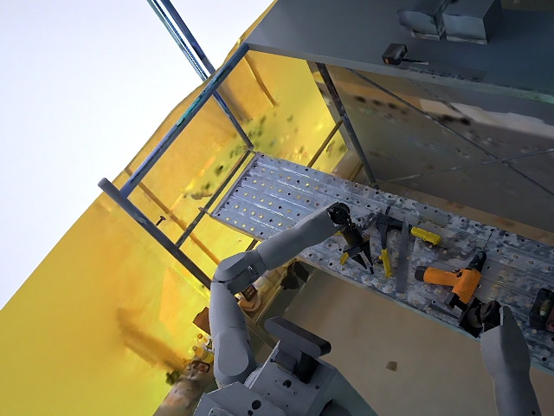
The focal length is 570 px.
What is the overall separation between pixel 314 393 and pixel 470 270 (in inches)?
29.68

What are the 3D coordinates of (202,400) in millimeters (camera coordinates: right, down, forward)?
(-180, 464, 1366)

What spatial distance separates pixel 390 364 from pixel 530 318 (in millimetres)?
1483

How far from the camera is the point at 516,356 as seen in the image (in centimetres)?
148.6

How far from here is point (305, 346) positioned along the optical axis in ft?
4.34

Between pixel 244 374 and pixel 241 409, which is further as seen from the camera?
pixel 244 374

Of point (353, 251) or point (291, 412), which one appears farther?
point (353, 251)

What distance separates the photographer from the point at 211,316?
176.2 centimetres

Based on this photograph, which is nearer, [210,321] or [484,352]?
[484,352]

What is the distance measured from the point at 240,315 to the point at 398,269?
1.962 ft

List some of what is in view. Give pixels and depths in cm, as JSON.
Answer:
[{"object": "grey flat metal strip", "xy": [399, 275], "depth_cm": 197.0}, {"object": "orange cordless drill", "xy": [467, 280], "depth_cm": 181.3}]

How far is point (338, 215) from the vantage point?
1.96m

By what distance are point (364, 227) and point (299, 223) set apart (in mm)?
301

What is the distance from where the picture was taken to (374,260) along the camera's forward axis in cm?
204.7

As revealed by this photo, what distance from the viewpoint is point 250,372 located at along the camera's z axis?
5.087ft

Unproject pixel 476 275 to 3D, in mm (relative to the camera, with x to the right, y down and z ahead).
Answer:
(641, 215, 1822)

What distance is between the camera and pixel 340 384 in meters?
1.41

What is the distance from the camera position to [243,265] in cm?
190.2
